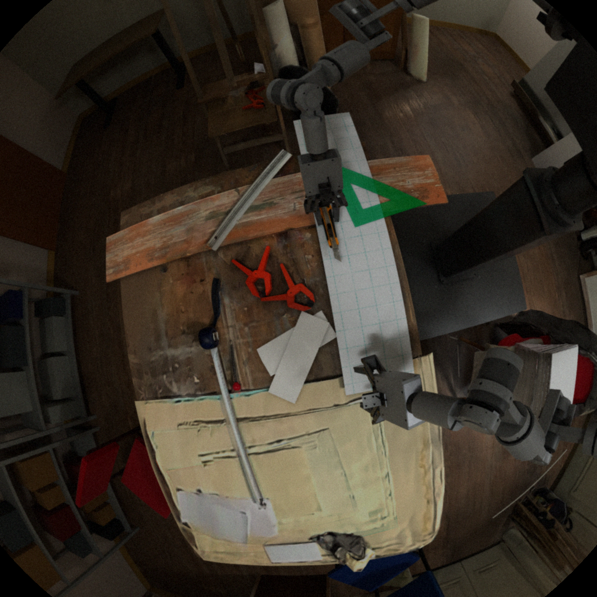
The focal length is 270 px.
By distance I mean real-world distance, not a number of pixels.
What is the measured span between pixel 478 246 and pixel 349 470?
761mm

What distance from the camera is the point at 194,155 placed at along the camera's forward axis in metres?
1.62

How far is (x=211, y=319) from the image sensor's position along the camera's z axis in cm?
76.3

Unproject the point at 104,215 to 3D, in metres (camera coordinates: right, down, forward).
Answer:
(-1.573, -0.674, 1.689)

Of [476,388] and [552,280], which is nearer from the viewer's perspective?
[476,388]

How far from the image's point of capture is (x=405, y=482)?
637 mm

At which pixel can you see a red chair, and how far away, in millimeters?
[100,463], 780 millimeters

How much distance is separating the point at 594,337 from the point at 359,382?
104.0 centimetres

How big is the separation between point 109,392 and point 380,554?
1.94 m

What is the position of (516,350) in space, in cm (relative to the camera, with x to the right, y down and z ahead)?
(92.7, 22.3, 85.4)

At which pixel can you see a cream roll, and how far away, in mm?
(420,61), 1335 mm

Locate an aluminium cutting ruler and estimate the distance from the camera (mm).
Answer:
[274,162], 771 mm

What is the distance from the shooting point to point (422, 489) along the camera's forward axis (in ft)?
2.04

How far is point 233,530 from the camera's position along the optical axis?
26.34 inches

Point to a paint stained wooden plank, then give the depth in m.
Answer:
(130,243), 0.818 m

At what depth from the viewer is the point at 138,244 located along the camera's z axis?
0.81 m

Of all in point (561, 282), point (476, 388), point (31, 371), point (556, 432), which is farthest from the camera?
point (561, 282)

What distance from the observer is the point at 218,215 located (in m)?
0.78

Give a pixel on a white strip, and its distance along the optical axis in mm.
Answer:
(287, 381), 711 mm

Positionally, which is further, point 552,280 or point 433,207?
point 552,280

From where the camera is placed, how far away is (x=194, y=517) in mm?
690

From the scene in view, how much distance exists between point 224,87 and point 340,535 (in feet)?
7.21
